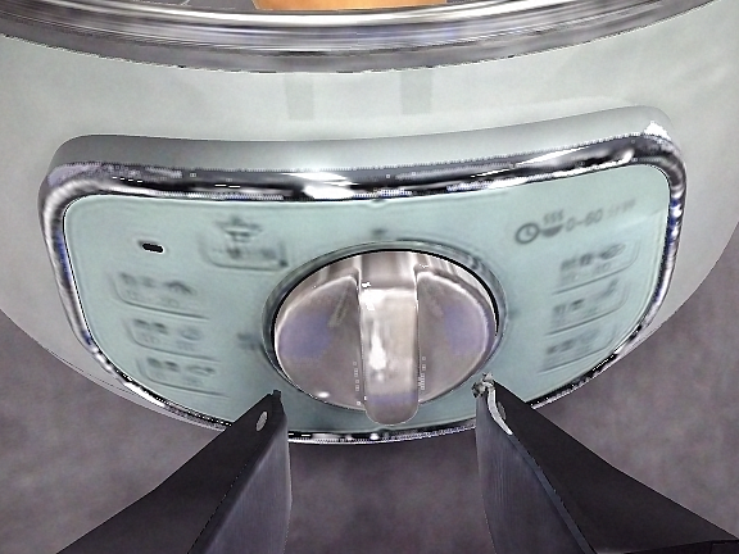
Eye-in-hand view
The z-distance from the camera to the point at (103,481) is 22.1 cm.
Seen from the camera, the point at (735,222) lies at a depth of 21.0 cm.
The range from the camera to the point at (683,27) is 12.7 cm.
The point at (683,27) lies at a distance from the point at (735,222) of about 9.8 cm.
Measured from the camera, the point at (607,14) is 11.8 cm away.
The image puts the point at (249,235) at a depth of 13.1 cm.
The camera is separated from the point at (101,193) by 12.9 cm.
